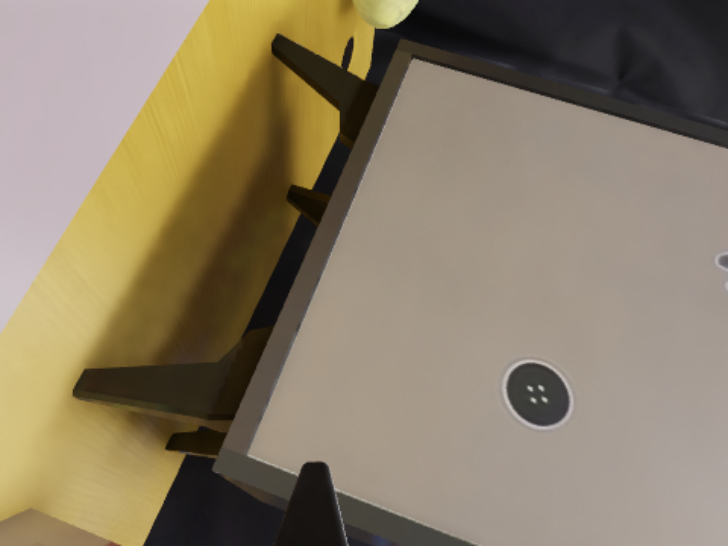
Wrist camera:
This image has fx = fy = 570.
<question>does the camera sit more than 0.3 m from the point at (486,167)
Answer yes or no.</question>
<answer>Yes.</answer>
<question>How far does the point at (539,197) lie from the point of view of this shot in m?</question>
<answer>0.458 m.</answer>
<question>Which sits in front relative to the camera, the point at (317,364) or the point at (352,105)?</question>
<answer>The point at (317,364).</answer>
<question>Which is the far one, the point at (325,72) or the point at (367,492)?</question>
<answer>The point at (325,72).</answer>
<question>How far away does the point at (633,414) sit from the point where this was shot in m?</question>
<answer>0.388 m.</answer>
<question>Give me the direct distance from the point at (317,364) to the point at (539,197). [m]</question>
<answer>0.222 m.</answer>
